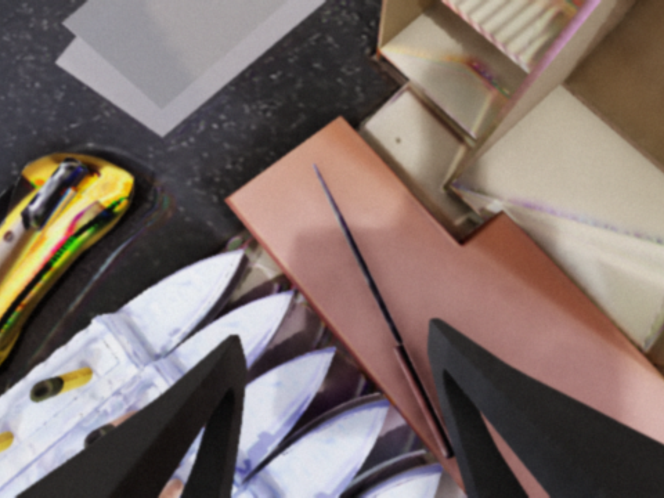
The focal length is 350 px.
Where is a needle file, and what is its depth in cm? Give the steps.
Position in the image: (408, 364)
Endpoints: (312, 163), (451, 457)
Size in pixels = √((451 − 312)² + (457 − 163)²) = 325 px
Real size ≈ 13.1 cm
Distance = focal length × real size / size in pixels = 350 × 13.1 / 325 = 14.1 cm
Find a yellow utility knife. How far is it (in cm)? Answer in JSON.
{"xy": [15, 248], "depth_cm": 16.3}
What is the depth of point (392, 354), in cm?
14.2
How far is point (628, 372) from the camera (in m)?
0.14
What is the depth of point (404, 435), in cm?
16.3
